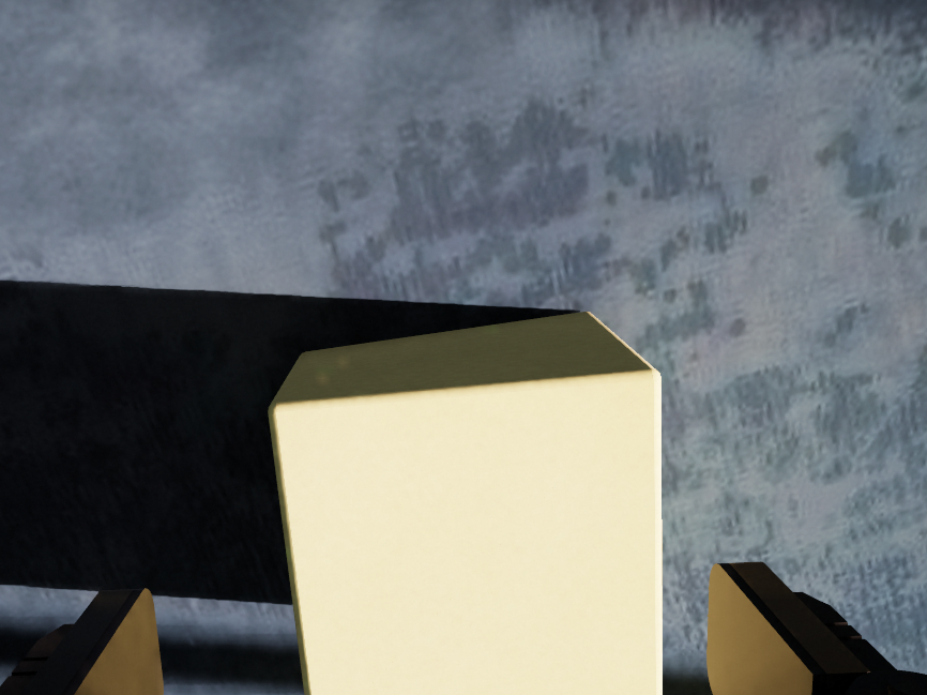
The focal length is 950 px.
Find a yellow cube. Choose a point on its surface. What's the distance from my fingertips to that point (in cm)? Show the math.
Where the fingertips would meet: pixel (431, 616), depth: about 15.3 cm
Yellow cube: pixel (536, 614), depth: about 18.0 cm
Ahead = object depth - fingertip depth = 18.0 - 15.3 = 2.7 cm
Right of the fingertips: about 2.1 cm
Down from the fingertips: about 0.5 cm
Total distance = sqrt(ahead^2 + right^2 + down^2) = sqrt(2.7^2 + 2.1^2 + 0.5^2) = 3.5 cm
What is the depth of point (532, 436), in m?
0.17
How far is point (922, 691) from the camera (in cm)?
9.9
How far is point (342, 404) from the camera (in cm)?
17.1
